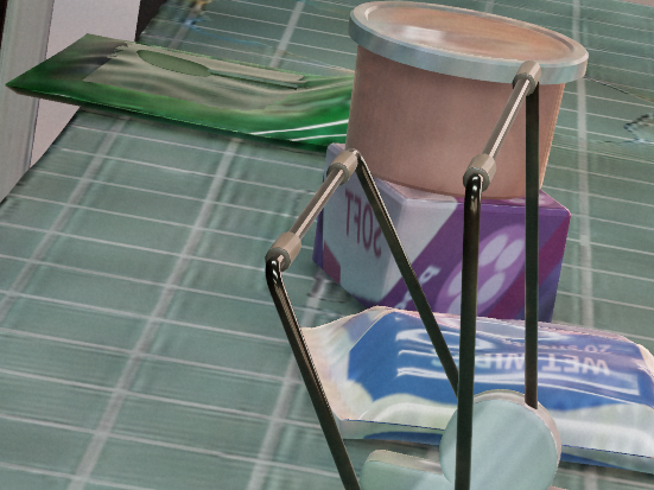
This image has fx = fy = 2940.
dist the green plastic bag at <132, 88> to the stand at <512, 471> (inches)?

18.0 in

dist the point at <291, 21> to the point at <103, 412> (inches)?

24.5 in

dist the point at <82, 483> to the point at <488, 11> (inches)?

31.9 in

